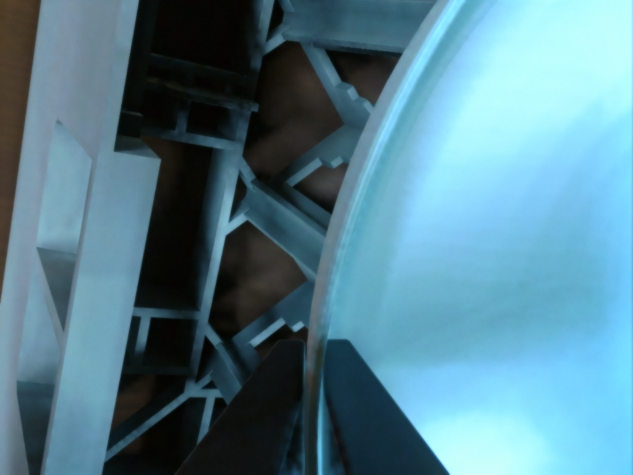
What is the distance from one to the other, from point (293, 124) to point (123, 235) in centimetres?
12.3

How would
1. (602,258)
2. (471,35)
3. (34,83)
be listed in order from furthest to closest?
(34,83) > (602,258) > (471,35)

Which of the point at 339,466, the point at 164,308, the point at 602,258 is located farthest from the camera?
the point at 164,308

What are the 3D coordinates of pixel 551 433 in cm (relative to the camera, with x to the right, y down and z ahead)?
(4.7, 3.9, 13.8)

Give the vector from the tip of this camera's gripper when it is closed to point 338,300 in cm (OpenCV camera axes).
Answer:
(0.4, -1.0, 0.1)

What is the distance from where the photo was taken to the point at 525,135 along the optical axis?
0.371 ft

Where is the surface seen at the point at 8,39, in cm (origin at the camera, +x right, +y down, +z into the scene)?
(-8.2, -5.2, 18.4)

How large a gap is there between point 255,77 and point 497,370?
0.109m

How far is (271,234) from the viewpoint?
185 mm

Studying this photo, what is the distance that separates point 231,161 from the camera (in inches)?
7.82

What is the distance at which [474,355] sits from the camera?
0.405 feet

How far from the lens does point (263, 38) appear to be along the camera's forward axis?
191mm

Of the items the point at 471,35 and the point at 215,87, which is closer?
the point at 471,35

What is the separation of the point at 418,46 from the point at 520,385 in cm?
7.6

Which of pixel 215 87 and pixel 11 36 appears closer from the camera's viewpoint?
pixel 11 36

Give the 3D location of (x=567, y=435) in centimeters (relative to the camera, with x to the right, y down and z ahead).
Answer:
(5.1, 4.0, 14.0)

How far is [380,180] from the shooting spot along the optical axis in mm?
104

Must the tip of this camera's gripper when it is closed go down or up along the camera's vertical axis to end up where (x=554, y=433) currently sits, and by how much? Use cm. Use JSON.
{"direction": "down", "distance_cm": 1.9}

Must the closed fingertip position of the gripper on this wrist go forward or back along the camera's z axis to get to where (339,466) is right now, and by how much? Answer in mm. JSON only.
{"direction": "back", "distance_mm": 29}

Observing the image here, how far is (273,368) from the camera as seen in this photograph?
0.307 ft

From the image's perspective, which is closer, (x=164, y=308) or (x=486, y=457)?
(x=486, y=457)

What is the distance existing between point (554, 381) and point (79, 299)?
0.089m

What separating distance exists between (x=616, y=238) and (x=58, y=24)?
0.124 m

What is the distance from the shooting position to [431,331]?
118 mm

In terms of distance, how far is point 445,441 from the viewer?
0.417ft

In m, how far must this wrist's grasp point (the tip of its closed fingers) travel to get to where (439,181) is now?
0.035
